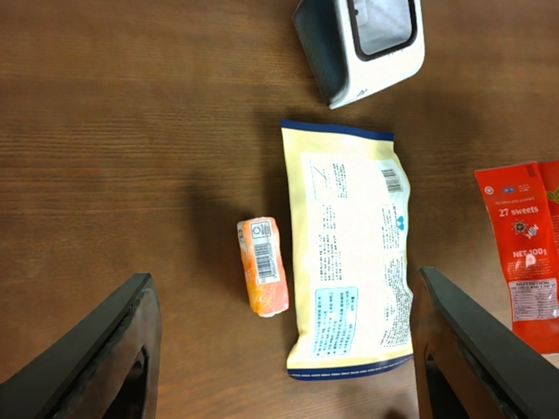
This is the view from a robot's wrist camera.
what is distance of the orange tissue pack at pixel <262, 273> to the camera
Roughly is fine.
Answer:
41 cm.
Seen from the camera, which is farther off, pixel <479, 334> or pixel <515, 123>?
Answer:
Pixel <515, 123>.
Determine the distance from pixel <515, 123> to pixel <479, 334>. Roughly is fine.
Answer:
61 cm.
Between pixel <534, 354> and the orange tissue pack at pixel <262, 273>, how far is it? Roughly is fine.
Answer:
35 cm.
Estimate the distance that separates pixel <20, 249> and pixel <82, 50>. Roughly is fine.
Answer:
16 cm.
